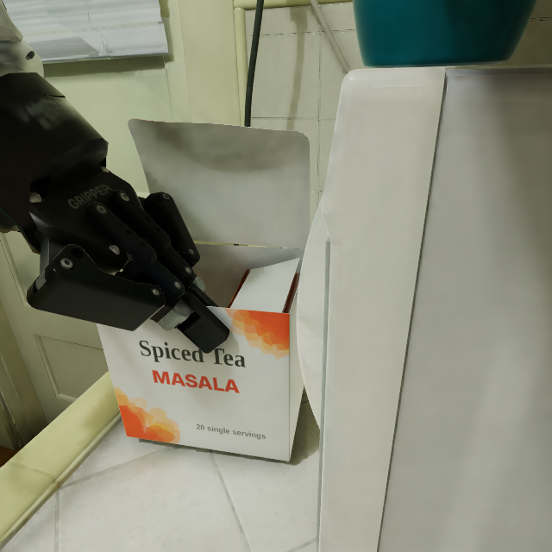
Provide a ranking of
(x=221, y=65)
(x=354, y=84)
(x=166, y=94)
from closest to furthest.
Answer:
(x=354, y=84), (x=221, y=65), (x=166, y=94)

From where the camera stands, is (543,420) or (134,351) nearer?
(543,420)

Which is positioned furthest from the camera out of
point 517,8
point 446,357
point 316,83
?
point 316,83

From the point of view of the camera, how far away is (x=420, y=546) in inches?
6.35

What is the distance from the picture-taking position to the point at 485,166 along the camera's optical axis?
3.80 inches

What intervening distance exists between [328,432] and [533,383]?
0.222 feet

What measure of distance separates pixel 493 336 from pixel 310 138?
0.547 meters

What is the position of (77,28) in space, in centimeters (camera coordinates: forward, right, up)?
(77.7, -37.8, 47.2)

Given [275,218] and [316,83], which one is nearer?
[275,218]

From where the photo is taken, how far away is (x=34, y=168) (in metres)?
0.194

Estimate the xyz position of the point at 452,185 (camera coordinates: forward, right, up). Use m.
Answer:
(0.100, 0.043, 0.022)

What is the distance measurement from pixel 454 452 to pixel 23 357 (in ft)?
5.144

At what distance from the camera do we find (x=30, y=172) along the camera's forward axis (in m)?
0.194

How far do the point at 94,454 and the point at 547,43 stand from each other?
0.633m

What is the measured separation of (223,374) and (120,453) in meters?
0.124

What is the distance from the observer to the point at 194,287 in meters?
0.251

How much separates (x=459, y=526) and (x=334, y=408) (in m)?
0.068

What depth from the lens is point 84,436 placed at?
327 millimetres

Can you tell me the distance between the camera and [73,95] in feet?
2.913

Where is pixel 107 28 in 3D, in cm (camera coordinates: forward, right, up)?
(76.1, -31.4, 46.2)

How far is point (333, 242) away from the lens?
0.115m

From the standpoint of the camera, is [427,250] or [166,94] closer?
[427,250]

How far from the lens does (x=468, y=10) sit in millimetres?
222
